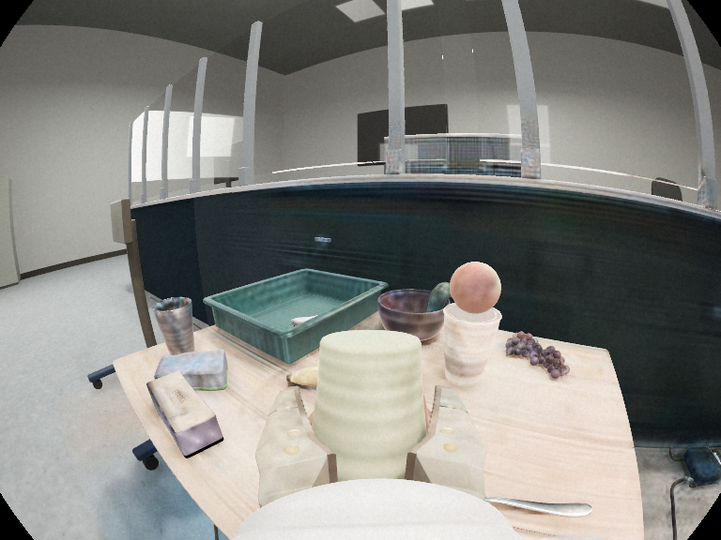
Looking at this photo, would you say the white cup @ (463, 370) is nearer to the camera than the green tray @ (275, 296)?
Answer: yep
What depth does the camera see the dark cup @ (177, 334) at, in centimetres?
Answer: About 42.6 cm.
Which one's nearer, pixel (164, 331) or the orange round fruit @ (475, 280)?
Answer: The orange round fruit @ (475, 280), it seems.
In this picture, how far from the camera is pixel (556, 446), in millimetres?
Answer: Around 249 mm.
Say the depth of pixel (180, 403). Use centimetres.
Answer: Close to 27.9 cm.
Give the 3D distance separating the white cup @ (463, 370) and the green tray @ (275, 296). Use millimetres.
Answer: Straight line: 511 mm.
